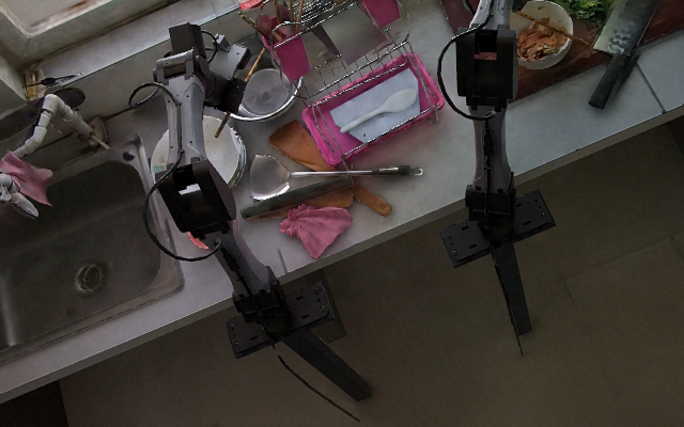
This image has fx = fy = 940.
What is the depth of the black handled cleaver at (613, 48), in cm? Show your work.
Actual span ~ 7.2 cm
Edges: (597, 40), (629, 56)
Span in pixels = sqrt((629 - 597)**2 + (56 - 40)**2) = 36 px
Distance = focal length * actual span / span in pixels = 940 * 7.2 / 36 = 188.0 cm
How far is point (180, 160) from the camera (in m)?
1.49
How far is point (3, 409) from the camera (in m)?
2.40
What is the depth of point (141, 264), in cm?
217.0
